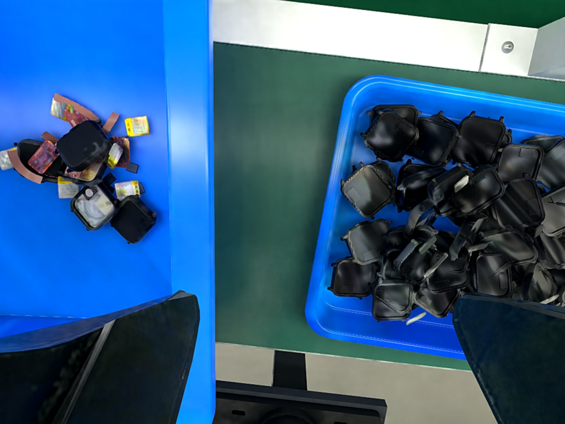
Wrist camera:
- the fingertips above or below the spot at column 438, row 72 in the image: below
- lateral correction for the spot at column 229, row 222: left
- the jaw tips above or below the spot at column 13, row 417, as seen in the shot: above
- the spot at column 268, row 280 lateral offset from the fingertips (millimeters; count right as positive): -27
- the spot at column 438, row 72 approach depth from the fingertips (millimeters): 269
